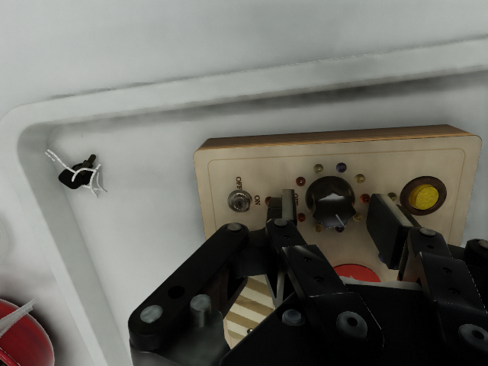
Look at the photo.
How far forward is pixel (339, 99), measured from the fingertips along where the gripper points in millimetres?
34 millimeters
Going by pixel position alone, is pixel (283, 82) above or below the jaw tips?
above
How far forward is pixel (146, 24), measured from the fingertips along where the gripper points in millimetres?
42 millimeters
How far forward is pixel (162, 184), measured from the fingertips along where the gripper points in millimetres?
35 millimeters
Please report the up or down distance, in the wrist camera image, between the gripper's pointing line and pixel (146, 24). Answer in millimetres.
95 millimeters up
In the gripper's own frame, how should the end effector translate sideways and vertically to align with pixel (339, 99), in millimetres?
5 millimeters to the right, 53 millimeters up
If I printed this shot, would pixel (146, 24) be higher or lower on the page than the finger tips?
higher
